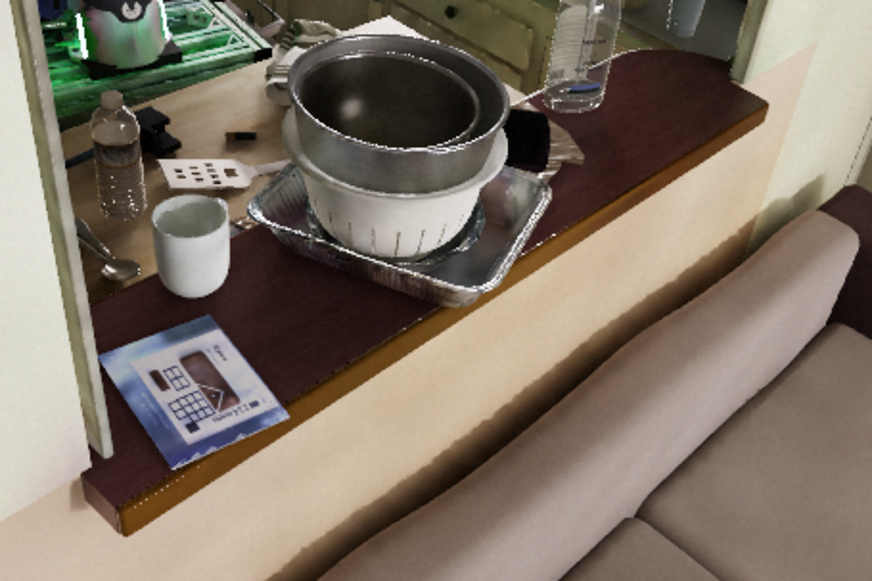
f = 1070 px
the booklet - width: 13.3 cm
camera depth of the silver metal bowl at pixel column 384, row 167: 116.0 cm
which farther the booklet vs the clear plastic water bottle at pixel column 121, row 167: the clear plastic water bottle
